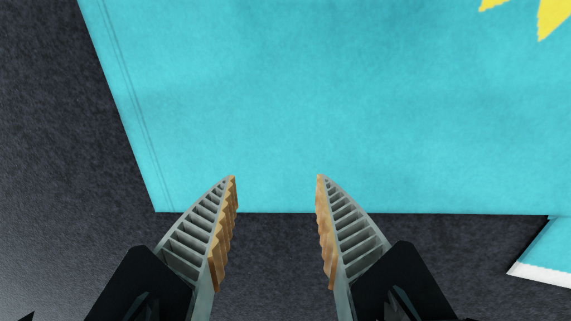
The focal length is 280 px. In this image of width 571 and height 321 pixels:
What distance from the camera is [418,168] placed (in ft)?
0.556

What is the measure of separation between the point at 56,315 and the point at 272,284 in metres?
0.293

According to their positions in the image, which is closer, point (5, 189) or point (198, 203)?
point (198, 203)

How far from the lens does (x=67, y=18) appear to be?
0.177 m

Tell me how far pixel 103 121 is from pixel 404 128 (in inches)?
8.19

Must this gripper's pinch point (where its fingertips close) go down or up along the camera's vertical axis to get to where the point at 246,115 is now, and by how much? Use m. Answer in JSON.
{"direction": "up", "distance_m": 0.044}

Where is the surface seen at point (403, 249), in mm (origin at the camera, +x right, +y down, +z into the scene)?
(30, 22, 70)

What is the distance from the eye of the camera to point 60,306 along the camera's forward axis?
32.6 cm

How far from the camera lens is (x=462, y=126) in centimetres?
15.5

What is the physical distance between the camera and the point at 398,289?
43 mm

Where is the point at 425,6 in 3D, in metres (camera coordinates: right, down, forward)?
(0.068, -0.075, 0.135)

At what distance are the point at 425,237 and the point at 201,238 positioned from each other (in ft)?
0.551

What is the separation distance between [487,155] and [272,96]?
0.128 meters

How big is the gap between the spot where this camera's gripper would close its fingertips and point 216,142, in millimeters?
97

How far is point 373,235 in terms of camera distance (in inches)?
3.11

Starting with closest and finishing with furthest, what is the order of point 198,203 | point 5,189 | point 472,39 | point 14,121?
1. point 198,203
2. point 472,39
3. point 14,121
4. point 5,189

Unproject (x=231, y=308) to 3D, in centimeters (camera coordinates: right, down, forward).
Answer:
(-5.2, 14.2, 26.6)

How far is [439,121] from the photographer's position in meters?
0.156

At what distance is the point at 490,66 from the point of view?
0.140 meters

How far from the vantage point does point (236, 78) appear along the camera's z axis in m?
0.168

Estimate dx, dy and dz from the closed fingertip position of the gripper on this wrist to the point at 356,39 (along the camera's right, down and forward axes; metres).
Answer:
(0.041, -0.079, 0.040)

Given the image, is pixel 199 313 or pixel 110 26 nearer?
pixel 199 313

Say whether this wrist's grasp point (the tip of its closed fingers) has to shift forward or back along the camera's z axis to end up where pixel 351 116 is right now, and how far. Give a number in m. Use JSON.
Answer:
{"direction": "forward", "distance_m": 0.057}

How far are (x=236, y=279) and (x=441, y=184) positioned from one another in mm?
184

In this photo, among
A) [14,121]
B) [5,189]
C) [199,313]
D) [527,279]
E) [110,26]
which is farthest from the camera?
[5,189]

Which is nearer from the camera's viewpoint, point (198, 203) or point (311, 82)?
point (198, 203)

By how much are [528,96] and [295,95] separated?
4.75 inches
